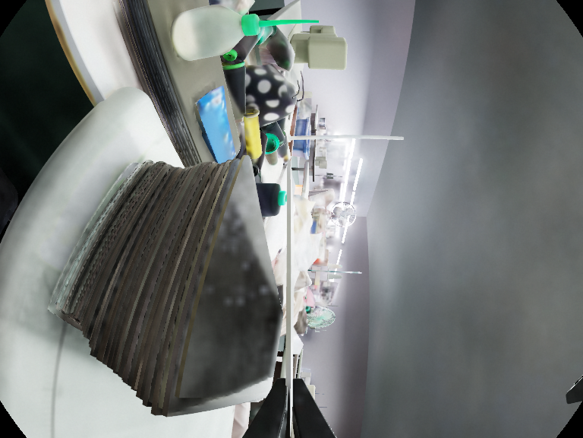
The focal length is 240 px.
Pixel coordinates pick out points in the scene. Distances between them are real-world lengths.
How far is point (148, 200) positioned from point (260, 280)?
117mm

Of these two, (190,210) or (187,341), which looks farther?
(190,210)

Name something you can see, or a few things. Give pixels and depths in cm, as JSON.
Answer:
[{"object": "blue packet", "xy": [219, 128], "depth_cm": 31.9}, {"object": "clear bottle", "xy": [197, 29], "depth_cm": 17.6}, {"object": "yellow thread spool", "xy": [253, 138], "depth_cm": 45.8}]

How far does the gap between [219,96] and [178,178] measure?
21.8 cm

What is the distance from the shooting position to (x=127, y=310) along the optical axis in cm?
8.5

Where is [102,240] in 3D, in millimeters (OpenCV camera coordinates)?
(-124, 14, 120)

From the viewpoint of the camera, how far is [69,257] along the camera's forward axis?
10.3cm

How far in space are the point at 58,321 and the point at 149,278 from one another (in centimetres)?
9.4

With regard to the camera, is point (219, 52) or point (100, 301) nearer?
point (100, 301)

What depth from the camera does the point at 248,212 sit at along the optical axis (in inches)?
6.11

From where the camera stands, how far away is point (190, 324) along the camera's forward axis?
80 millimetres

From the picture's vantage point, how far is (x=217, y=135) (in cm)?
31.9

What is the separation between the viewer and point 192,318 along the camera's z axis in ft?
0.267

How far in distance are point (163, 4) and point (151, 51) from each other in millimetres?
59

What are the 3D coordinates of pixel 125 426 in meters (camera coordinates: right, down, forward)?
(-0.153, 0.191, 0.118)

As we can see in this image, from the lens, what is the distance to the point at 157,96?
20.9 centimetres

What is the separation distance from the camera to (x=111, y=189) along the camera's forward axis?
0.140 m

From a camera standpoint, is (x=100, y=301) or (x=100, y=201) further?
(x=100, y=201)
